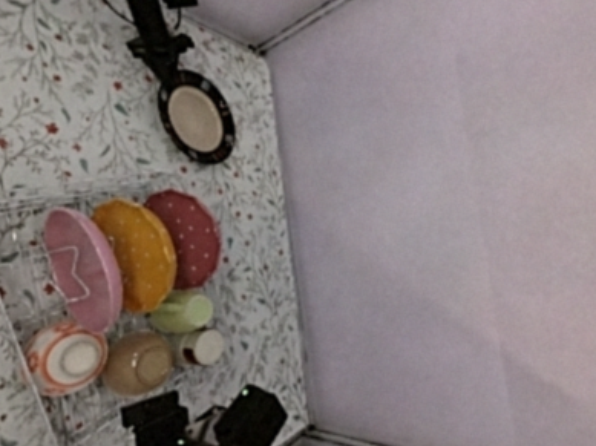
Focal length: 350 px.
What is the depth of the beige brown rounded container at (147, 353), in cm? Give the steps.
Actual size ≈ 10.9 cm
Edges: (115, 342), (159, 386)
Size in the image = √((159 - 115)² + (386 - 342)²) = 62 px
Distance = focal length × actual size / size in the image = 350 × 10.9 / 62 = 61.5 cm
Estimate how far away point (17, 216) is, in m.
0.56
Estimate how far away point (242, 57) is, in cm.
103.1
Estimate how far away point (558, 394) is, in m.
0.70
